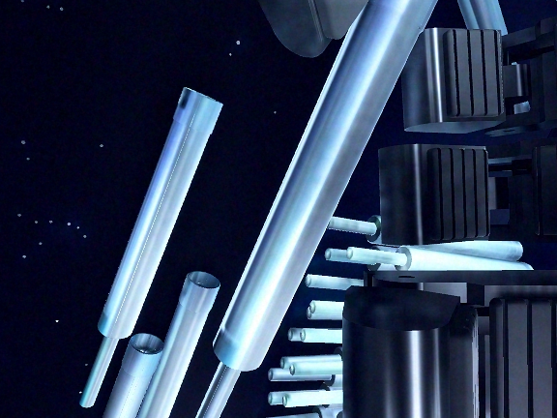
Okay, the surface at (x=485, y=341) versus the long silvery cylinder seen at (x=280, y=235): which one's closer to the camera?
The surface at (x=485, y=341)

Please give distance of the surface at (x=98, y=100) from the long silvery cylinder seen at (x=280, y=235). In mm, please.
103 mm

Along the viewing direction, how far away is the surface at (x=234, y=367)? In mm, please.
112 mm

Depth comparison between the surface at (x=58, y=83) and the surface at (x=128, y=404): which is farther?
The surface at (x=128, y=404)

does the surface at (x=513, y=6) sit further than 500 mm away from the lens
Nope

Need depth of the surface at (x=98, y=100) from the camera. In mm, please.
158 mm

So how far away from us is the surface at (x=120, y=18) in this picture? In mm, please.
150 mm

